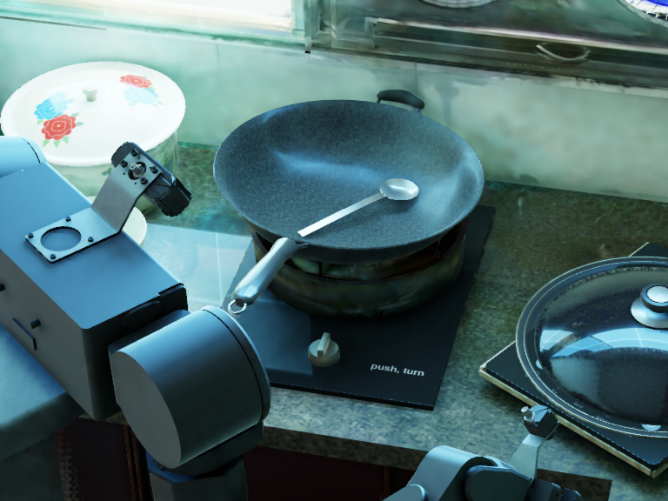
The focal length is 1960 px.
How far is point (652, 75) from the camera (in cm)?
273.6
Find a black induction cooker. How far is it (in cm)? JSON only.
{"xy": [524, 390], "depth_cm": 249.9}
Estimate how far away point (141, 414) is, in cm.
182.0
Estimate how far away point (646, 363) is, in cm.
247.4
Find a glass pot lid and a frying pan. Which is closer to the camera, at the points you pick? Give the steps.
Glass pot lid: at (612, 370), depth ≈ 247.8 cm
Frying pan: at (298, 175), depth ≈ 278.3 cm
Comparison: 247.8 < 278.3
Answer: glass pot lid
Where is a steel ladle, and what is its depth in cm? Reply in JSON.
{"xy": [406, 192], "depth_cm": 276.2}
